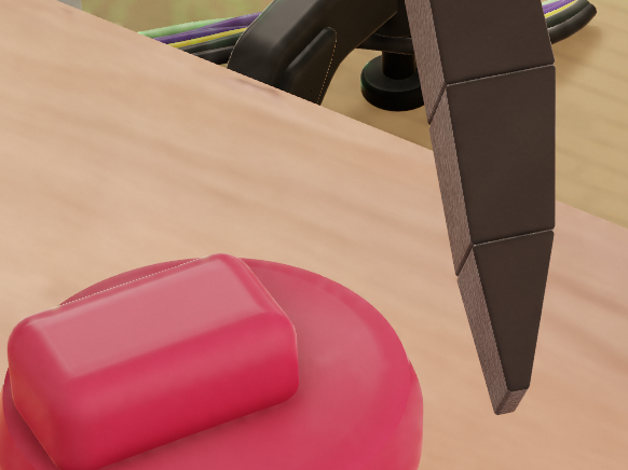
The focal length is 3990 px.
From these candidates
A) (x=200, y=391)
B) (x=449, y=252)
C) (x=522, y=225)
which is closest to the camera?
(x=200, y=391)

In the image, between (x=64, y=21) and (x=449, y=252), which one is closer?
(x=449, y=252)

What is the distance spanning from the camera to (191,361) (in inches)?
19.55

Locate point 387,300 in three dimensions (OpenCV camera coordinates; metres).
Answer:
(0.017, 0.015, 0.920)

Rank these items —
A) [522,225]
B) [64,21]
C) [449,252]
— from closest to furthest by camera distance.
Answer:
[522,225] → [449,252] → [64,21]

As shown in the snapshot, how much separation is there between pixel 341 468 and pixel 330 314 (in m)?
0.029

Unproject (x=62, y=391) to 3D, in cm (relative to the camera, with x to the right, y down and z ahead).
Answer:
(-3.1, 1.9, 49.3)

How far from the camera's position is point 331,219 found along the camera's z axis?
945mm

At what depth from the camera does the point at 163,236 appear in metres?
0.942

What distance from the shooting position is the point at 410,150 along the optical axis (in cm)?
96.5

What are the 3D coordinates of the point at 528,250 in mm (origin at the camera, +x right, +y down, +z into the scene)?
(29, 2, 547)

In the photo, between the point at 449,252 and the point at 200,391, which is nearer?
the point at 200,391

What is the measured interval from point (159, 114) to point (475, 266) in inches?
17.28

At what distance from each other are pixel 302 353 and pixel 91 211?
1.448ft

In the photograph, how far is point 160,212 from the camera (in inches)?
37.39

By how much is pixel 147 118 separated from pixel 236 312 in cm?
48.1

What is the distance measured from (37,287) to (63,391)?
43.8 cm

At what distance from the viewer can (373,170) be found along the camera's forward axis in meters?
0.959

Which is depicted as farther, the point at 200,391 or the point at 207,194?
the point at 207,194

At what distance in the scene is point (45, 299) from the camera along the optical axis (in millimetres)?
926

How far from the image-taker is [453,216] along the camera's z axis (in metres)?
0.557

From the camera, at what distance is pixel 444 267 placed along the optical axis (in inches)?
36.57
